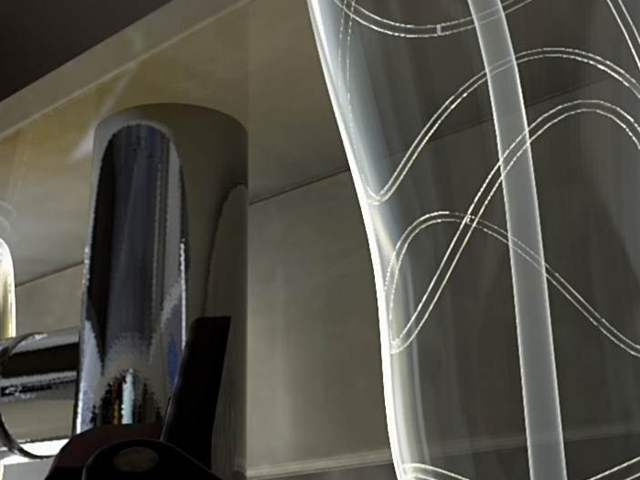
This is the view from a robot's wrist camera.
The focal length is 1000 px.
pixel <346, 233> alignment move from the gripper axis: 2.0 centimetres left, then 4.9 centimetres down
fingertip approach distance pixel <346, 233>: 17.9 centimetres
